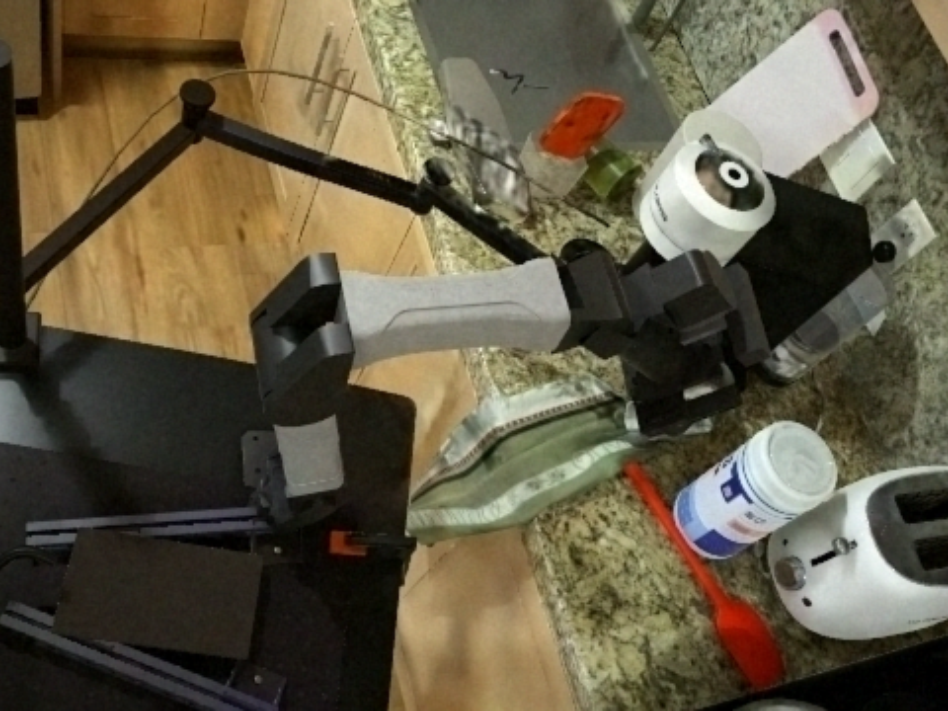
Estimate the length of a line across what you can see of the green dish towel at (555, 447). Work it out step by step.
True size ~ 15.7 cm
Edges: (526, 389), (579, 493)
Size in the image = sqrt((579 - 526)**2 + (493 - 389)**2) = 117 px
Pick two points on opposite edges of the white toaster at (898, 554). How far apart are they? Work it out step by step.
True size ~ 20.5 cm
Edges: (868, 478), (927, 625)
Size in the image = sqrt((927 - 868)**2 + (625 - 478)**2) = 158 px
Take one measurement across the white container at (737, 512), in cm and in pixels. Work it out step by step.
True size ~ 10.6 cm
Edges: (732, 452), (777, 529)
Size in the image = sqrt((777 - 732)**2 + (529 - 452)**2) = 89 px
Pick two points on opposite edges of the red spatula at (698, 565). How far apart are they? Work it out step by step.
True size ~ 32.5 cm
Edges: (630, 463), (775, 681)
Size in the image = sqrt((775 - 630)**2 + (681 - 463)**2) = 262 px
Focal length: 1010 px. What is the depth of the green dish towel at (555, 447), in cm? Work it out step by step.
Distance from the camera = focal length * true size / size in the image = 1010 * 15.7 / 117 = 135.5 cm
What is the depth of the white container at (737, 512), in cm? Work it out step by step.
Distance from the camera = focal length * true size / size in the image = 1010 * 10.6 / 89 = 120.3 cm
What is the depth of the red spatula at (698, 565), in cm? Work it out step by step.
Distance from the camera = focal length * true size / size in the image = 1010 * 32.5 / 262 = 125.3 cm
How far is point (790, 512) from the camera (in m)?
1.19
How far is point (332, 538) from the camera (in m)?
1.14
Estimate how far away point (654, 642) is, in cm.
124.7
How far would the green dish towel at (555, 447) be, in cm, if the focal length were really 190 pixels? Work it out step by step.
Distance from the camera = focal length * true size / size in the image = 190 * 15.7 / 117 = 25.5 cm
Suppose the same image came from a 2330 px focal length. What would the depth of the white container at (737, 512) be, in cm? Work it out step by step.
Distance from the camera = focal length * true size / size in the image = 2330 * 10.6 / 89 = 277.5 cm
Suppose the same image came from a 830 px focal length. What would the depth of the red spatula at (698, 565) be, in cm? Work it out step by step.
Distance from the camera = focal length * true size / size in the image = 830 * 32.5 / 262 = 103.0 cm
